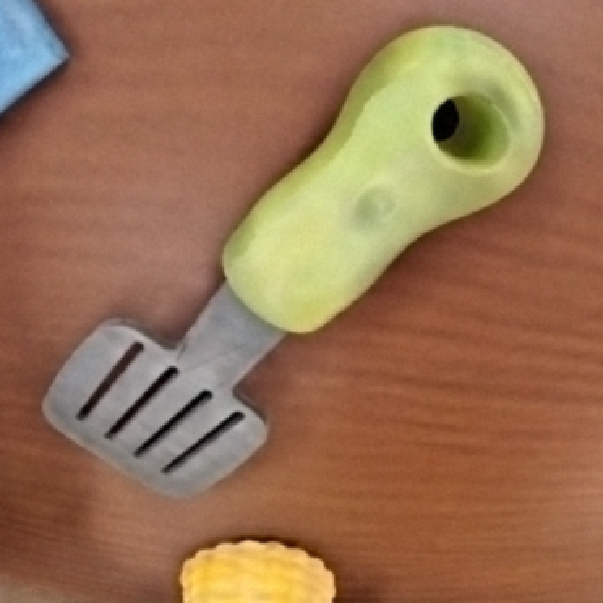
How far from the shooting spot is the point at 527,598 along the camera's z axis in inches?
4.55

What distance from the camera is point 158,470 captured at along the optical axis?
0.08 meters

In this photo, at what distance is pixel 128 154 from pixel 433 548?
10.6 cm

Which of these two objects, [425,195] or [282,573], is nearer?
[425,195]

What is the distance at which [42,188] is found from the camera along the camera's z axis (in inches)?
2.63

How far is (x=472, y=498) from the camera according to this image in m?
0.09

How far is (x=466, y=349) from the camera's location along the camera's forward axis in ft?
0.26

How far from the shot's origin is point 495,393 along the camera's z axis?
0.08m

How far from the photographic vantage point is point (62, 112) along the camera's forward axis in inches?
2.45

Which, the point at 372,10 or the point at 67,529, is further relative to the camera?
the point at 67,529

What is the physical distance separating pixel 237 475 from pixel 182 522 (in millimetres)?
22

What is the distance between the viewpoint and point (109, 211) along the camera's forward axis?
0.226 ft

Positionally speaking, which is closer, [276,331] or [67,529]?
[276,331]

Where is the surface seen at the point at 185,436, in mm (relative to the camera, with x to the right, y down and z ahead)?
(-19, 22, 76)

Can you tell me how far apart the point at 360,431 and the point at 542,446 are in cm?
4.0

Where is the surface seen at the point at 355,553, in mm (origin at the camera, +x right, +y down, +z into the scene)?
(13, 60, 102)
